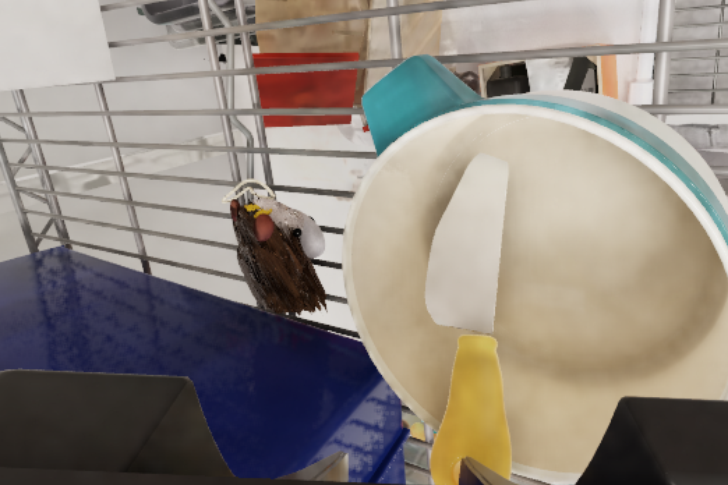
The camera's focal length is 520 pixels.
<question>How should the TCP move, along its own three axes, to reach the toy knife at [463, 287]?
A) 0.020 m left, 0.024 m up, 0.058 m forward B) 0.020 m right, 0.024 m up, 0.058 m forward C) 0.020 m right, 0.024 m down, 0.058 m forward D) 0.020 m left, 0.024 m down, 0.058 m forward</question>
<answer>B) 0.020 m right, 0.024 m up, 0.058 m forward</answer>
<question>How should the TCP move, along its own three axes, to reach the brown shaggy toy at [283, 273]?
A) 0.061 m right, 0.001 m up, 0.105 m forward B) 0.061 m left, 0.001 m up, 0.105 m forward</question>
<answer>B) 0.061 m left, 0.001 m up, 0.105 m forward</answer>
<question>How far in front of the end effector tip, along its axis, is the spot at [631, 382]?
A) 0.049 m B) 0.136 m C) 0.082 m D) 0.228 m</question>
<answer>A) 0.049 m</answer>
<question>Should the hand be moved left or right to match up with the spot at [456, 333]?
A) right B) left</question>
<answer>A) right</answer>
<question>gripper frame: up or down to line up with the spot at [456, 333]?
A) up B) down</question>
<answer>B) down</answer>
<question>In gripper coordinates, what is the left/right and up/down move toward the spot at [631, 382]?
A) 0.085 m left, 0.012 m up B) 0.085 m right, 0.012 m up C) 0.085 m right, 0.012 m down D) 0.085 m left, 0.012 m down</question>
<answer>C) 0.085 m right, 0.012 m down</answer>
